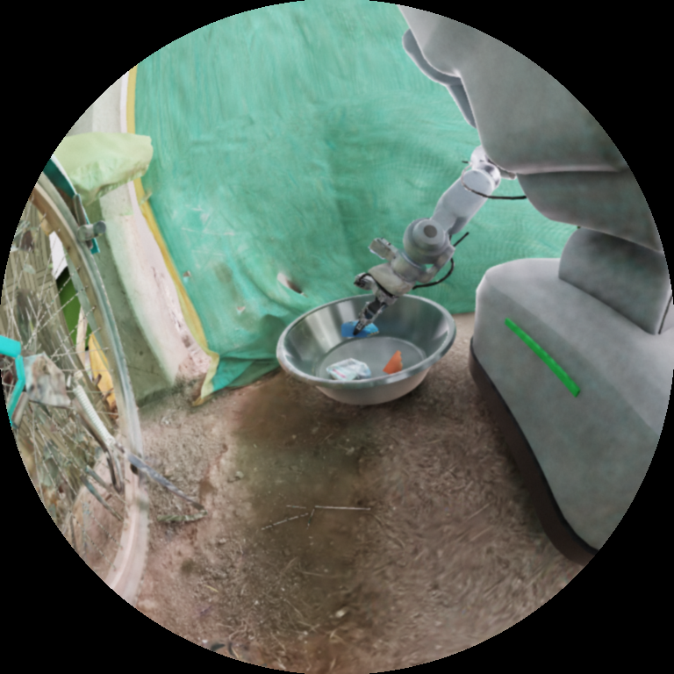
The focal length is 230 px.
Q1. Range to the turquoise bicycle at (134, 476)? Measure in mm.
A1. 255

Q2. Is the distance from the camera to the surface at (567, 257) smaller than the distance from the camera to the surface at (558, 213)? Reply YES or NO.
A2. NO

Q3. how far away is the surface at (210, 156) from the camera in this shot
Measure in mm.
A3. 482

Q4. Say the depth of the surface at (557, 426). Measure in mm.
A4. 158

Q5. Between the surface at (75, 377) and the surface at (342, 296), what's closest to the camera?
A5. surface at (75, 377)

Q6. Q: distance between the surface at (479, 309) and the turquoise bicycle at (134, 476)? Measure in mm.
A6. 696

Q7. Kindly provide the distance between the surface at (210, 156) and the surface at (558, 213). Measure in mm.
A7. 826

